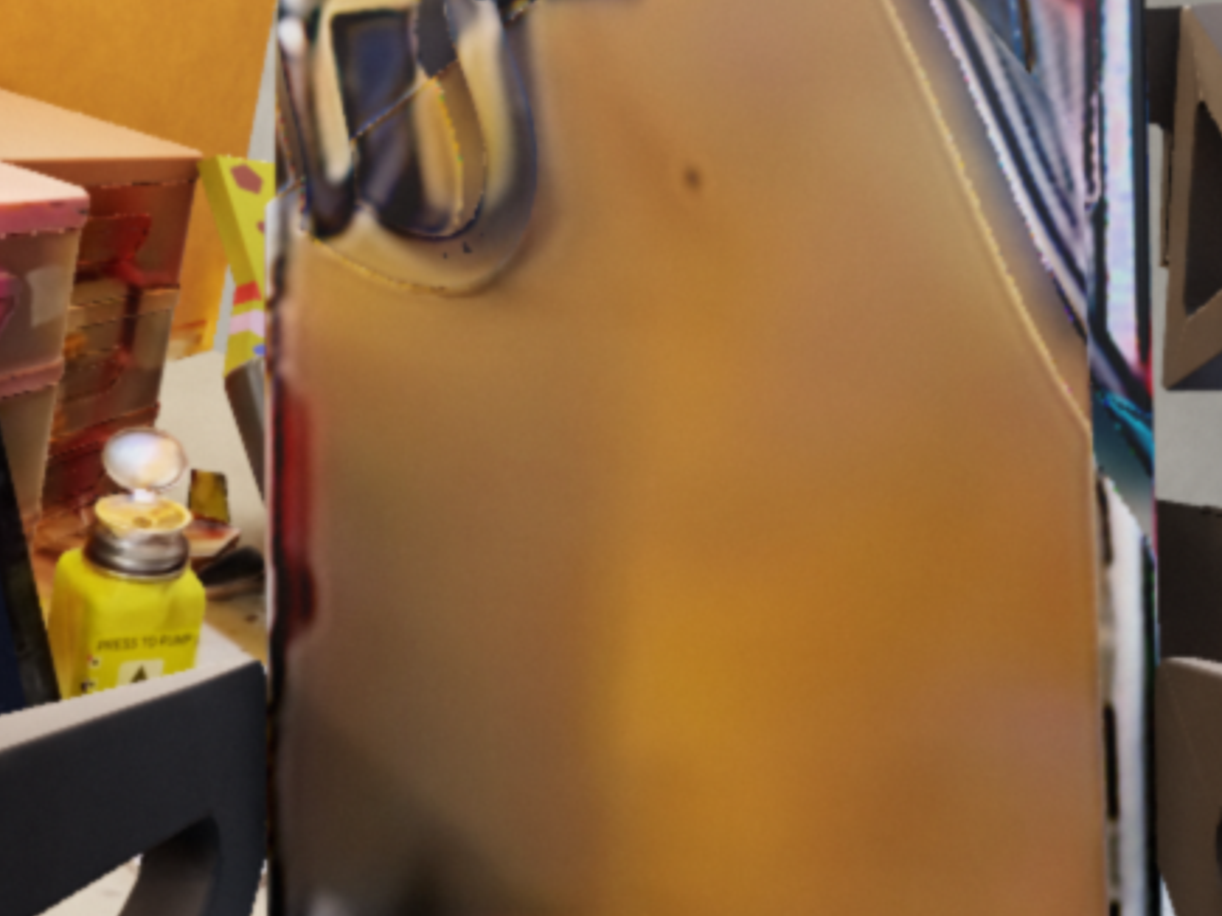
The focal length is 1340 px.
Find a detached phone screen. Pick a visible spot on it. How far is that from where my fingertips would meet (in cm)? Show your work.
Where the fingertips would meet: at (709, 731), depth ≈ 11.3 cm
Detached phone screen: at (858, 46), depth ≈ 11.2 cm
Ahead = object depth - fingertip depth = 11.2 - 11.3 = -0.1 cm
Right of the fingertips ≈ 1.2 cm
Down from the fingertips ≈ -5.7 cm
Total distance = √(ahead² + right² + down²) = √((-0.1)² + 1.2² + (-5.7)²) = 5.8 cm
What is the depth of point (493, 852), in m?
0.110
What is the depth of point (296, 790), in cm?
11.0
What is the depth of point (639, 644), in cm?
11.0
